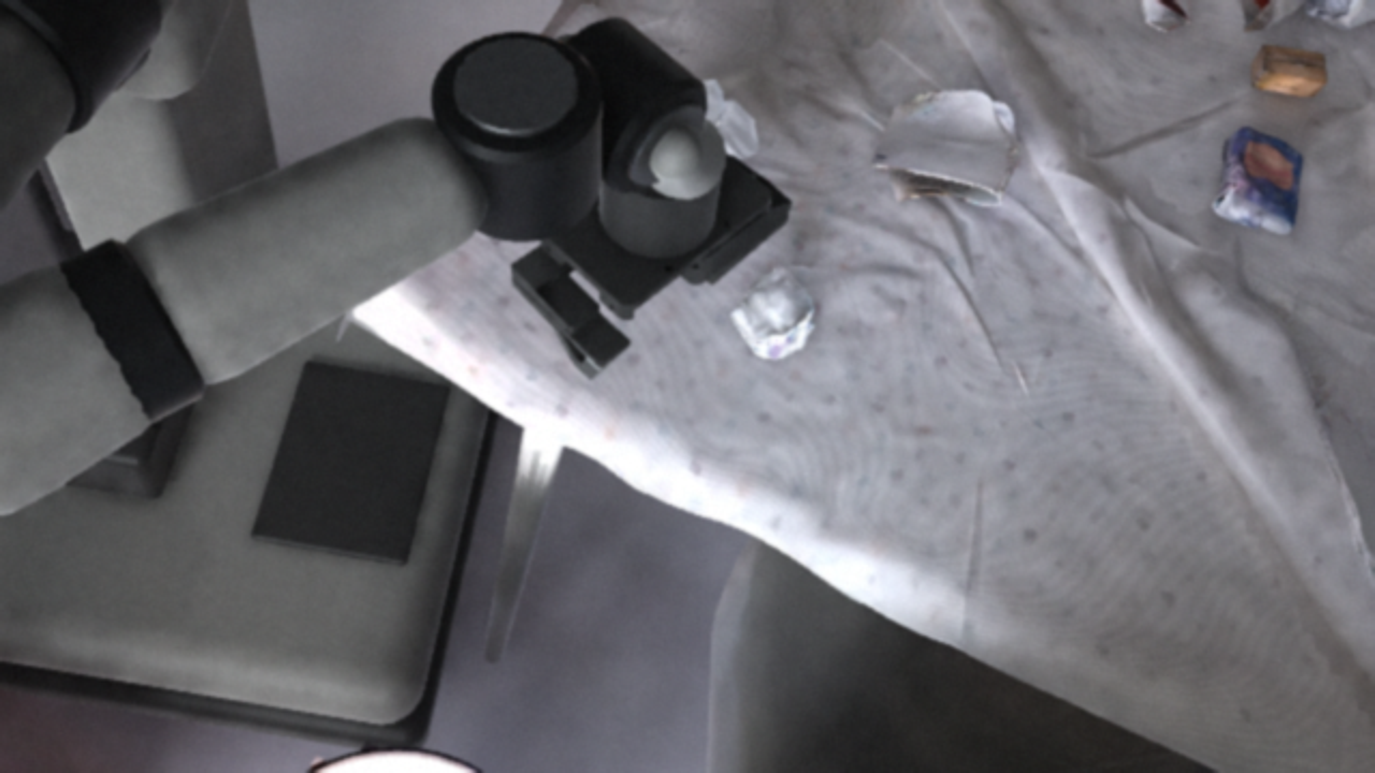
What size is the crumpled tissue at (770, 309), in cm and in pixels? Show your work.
Actual size ≈ 5.1 cm
Endpoints: (750, 285), (803, 347)
Size in the image = sqrt((803 - 750)^2 + (347 - 285)^2) = 82 px
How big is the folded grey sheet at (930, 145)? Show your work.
Actual size ≈ 9.6 cm
Endpoints: (878, 143), (1020, 150)
Size in the image = sqrt((1020 - 878)^2 + (150 - 143)^2) = 142 px
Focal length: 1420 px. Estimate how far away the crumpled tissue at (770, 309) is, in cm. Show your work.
Depth = focal length * actual size / size in the image = 1420 * 5.1 / 82 = 88.3 cm
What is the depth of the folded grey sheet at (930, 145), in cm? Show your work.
Depth = focal length * actual size / size in the image = 1420 * 9.6 / 142 = 96.0 cm
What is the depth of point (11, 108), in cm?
56.1
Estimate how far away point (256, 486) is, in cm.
137.8
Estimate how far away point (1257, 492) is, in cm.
87.7
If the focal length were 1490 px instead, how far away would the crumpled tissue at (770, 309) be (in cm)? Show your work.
Depth = focal length * actual size / size in the image = 1490 * 5.1 / 82 = 92.7 cm
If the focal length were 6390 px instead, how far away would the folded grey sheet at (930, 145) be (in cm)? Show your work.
Depth = focal length * actual size / size in the image = 6390 * 9.6 / 142 = 432.0 cm
